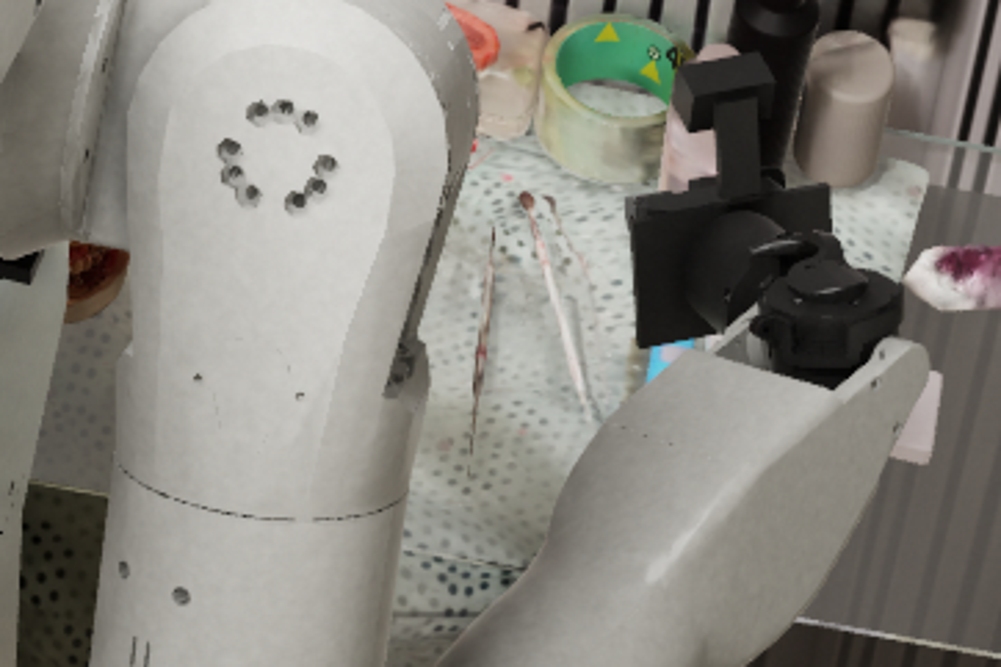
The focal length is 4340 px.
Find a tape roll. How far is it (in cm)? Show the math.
Location: (629, 37)
Edge pixels: (583, 176), (632, 14)
Size in pixels = √((632 − 583)² + (176 − 14)²) = 169 px
Physical size ≈ 10.0 cm
Distance from the camera = focal length × physical size / size in pixels = 4340 × 10.0 / 169 = 256.8 cm
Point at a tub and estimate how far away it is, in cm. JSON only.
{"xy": [828, 101], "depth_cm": 240.4}
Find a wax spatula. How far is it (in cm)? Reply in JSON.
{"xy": [557, 308], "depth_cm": 235.0}
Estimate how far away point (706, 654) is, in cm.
188.7
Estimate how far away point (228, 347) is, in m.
1.600
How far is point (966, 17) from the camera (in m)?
2.439
